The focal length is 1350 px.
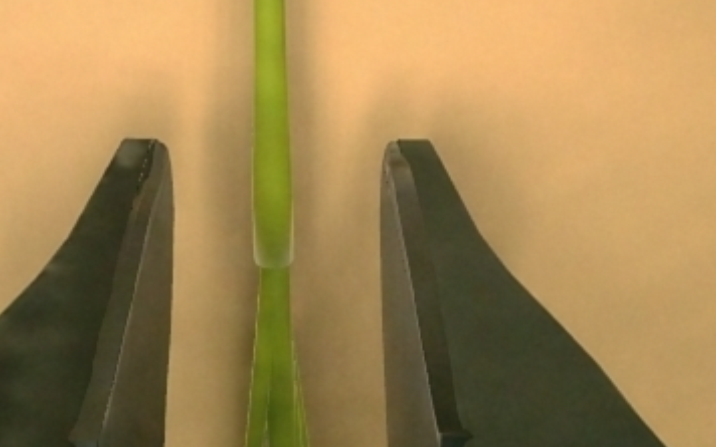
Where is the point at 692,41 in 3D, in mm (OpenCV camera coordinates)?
(47, -26, 190)

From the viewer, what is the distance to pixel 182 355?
21.7 cm

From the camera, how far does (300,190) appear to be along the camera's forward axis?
0.659 feet

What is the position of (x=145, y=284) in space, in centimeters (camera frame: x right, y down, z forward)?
(-2.3, 0.7, 14.6)

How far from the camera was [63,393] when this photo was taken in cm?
12.3

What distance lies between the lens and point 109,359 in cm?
12.8

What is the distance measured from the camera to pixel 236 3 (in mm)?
184

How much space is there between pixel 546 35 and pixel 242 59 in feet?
0.140

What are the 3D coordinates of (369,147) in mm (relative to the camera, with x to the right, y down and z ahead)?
(2, -11, 197)

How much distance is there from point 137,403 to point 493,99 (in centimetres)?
7.7

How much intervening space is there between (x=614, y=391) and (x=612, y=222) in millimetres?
83

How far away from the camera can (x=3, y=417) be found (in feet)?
0.393

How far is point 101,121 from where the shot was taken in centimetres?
19.3

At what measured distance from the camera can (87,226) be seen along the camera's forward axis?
0.147 metres

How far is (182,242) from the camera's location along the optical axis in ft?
0.672
